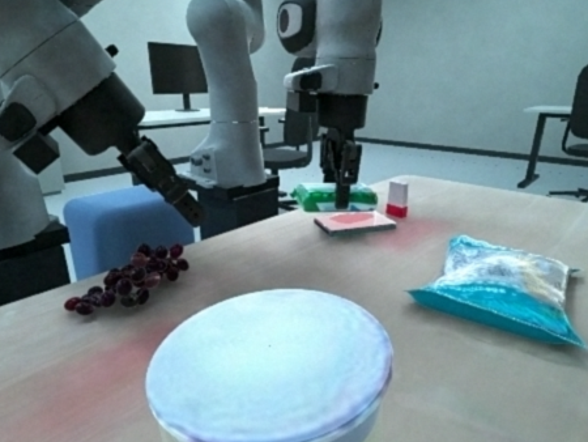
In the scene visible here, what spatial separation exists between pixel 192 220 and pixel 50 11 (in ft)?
0.703

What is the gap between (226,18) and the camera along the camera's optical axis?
2.473 feet

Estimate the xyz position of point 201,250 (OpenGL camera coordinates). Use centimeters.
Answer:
(-14.1, -4.6, -61.3)

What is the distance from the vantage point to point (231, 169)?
0.902m

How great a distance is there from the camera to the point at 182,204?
1.350 ft

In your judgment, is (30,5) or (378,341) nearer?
(378,341)

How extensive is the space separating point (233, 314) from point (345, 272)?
16.07 inches

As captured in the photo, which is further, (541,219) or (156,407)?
(541,219)

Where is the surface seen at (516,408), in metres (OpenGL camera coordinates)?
(0.177, -0.149, -0.316)

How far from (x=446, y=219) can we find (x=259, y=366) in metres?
0.714

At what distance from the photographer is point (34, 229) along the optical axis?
1.987ft

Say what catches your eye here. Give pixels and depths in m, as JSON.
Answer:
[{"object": "blue snack bag", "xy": [514, 298], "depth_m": 0.412}, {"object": "white stamp", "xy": [396, 191], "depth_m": 0.765}, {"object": "green wipes pack", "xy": [310, 200], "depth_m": 0.619}]

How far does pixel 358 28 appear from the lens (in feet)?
1.786

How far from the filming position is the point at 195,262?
0.572m

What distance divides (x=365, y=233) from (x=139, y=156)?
1.388 ft

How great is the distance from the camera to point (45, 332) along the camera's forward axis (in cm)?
40.7

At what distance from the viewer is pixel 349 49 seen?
0.552m
